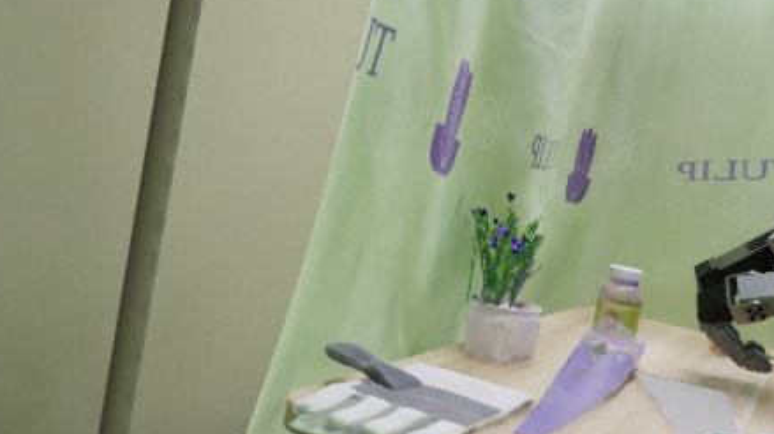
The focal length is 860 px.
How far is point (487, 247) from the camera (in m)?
1.07
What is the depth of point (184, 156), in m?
2.06
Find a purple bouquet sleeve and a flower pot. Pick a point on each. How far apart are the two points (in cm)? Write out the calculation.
Purple bouquet sleeve: at (600, 376), depth ≈ 97.4 cm
Flower pot: at (491, 320), depth ≈ 103.5 cm
Offset in the image plane ≈ 13.1 cm
Depth offset = 103.5 - 97.4 = 6.1 cm
Total distance = √(offset in the image plane² + depth offset²) = √(13.1² + 6.1²) = 14.5 cm
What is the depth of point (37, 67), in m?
1.65
